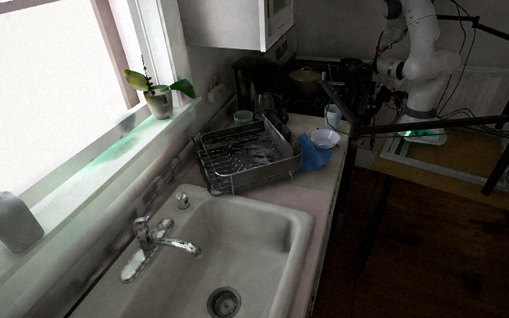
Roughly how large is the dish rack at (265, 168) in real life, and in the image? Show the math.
True size ≈ 43.8 cm
Opposite edges: (200, 170), (298, 139)
Size in pixels = √((298 - 200)² + (170 - 139)²) = 103 px
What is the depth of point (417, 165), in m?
1.324
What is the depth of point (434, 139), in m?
1.399
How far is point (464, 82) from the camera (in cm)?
201.0
